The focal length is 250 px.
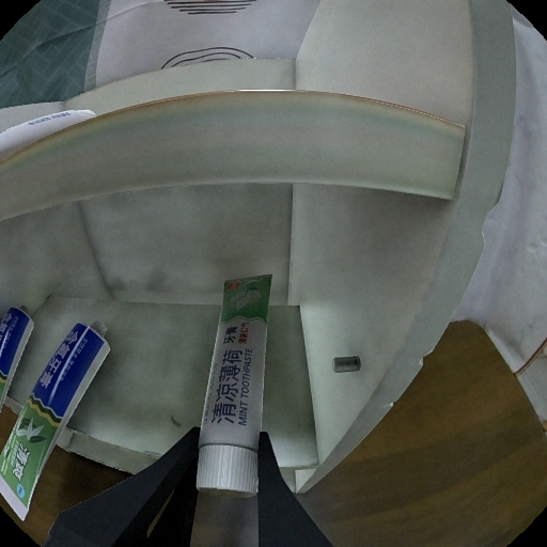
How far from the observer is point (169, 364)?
16.3cm

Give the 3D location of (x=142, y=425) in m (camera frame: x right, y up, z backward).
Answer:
(-0.083, -0.096, -0.120)

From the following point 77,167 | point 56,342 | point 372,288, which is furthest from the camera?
point 56,342

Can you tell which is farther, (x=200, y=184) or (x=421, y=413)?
(x=421, y=413)

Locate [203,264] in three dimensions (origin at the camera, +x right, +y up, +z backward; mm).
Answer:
(-96, 12, -330)

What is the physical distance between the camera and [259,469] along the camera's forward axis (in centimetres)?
6.4

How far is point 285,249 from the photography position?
0.320 m

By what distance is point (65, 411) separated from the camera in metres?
0.100

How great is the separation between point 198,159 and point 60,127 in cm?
14.7

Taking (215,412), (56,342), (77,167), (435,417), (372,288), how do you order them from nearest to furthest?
1. (77,167)
2. (372,288)
3. (215,412)
4. (56,342)
5. (435,417)

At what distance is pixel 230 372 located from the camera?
0.113 metres

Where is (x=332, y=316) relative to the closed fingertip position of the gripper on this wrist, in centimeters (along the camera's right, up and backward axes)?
(4.5, 5.7, -0.8)

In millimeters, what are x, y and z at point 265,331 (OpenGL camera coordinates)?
(-5, -36, -151)

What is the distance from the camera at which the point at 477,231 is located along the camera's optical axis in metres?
0.030

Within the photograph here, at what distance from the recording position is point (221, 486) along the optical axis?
6.5 centimetres

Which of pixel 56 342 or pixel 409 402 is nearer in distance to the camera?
pixel 56 342

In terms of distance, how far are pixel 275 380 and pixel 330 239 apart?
0.104m

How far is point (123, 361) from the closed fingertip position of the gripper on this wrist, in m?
0.118

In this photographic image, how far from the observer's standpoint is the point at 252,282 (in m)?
0.203

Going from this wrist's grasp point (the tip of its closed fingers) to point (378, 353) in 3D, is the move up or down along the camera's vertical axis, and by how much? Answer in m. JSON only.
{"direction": "up", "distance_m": 0.055}

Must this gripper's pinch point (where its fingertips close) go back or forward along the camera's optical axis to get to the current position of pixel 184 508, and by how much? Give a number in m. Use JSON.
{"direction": "back", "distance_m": 0.032}

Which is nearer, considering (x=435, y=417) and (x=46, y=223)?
(x=46, y=223)

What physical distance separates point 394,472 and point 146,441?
0.283m

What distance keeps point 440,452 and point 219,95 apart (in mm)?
397

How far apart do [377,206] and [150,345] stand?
0.189 m

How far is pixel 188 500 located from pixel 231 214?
0.279m

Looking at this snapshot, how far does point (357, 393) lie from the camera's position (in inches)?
2.65
